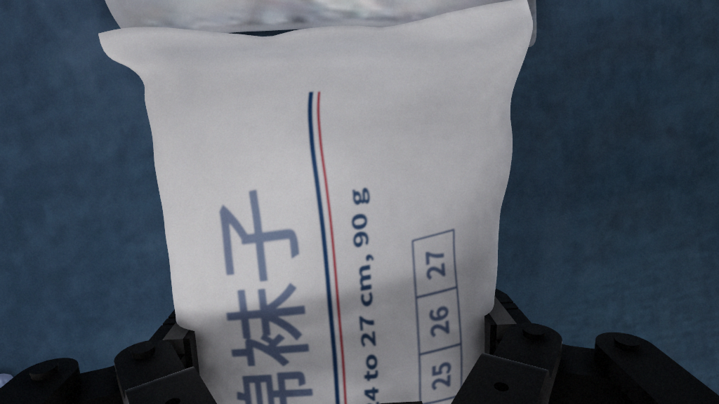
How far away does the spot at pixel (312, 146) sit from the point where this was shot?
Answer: 10.1 cm
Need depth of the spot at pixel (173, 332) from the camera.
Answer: 11.1 cm
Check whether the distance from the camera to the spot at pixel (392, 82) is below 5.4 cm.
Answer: no
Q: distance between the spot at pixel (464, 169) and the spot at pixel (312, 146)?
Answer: 3.7 cm
